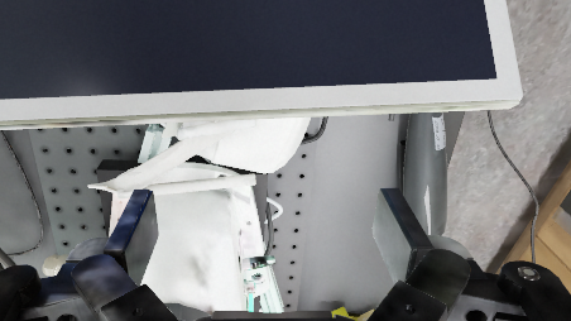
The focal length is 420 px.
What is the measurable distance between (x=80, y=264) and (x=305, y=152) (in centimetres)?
35.4

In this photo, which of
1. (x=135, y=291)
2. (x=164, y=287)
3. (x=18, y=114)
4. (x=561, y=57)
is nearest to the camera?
(x=135, y=291)

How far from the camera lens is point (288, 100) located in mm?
132

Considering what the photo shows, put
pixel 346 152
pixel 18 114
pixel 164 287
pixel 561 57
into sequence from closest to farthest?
pixel 18 114 → pixel 164 287 → pixel 346 152 → pixel 561 57

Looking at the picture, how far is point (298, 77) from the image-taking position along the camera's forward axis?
5.23 inches

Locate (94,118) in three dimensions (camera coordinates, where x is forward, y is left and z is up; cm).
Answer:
(12.6, 6.0, 1.3)

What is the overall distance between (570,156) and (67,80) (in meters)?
1.621

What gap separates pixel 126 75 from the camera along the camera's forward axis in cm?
13.0

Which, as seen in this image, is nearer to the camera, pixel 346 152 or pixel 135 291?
pixel 135 291

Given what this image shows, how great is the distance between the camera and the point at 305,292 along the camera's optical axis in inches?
22.58

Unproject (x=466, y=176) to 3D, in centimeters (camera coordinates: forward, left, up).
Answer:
(142.0, -59.6, -5.2)

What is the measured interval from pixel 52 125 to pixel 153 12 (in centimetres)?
4.9

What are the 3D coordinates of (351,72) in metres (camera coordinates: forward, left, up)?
(0.134, -0.021, 0.028)

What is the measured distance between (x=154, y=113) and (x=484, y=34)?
10.9cm

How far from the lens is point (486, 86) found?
13.7cm

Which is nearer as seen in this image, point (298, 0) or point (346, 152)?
point (298, 0)

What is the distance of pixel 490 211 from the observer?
1.498 metres

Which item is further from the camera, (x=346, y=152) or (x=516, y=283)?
(x=346, y=152)

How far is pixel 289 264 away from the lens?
53.1 cm

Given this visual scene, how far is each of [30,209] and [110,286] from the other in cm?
45.0

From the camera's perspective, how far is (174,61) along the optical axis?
13.1 centimetres

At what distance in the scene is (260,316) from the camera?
101 mm

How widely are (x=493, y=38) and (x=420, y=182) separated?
32.8 centimetres
